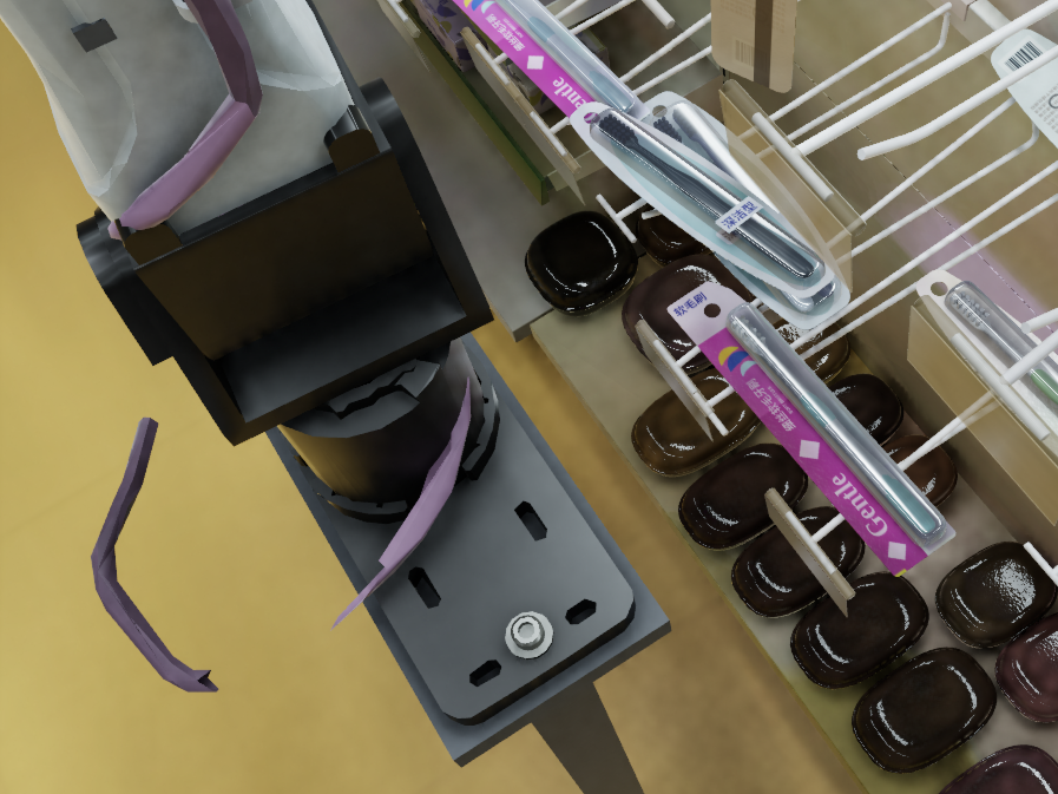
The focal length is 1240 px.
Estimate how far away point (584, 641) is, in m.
0.382
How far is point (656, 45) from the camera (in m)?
1.405
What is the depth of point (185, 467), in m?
1.654
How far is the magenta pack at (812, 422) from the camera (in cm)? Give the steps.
True span ≈ 22.8 cm
Edge pixels: (697, 288), (927, 556)
Span in the image = sqrt((927 - 697)^2 + (556 - 288)^2) = 353 px
Distance from the camera = focal length * true span / span in the image = 1240 * 22.8 / 353 = 80.1 cm
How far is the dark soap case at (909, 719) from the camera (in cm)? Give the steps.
True span ≈ 14.9 cm
Edge pixels: (864, 750), (984, 670)
Span in the image = sqrt((984 - 864)^2 + (750 - 670)^2) = 144 px
Distance from the camera = focal length * true span / span in the image = 1240 * 14.9 / 144 = 128.3 cm
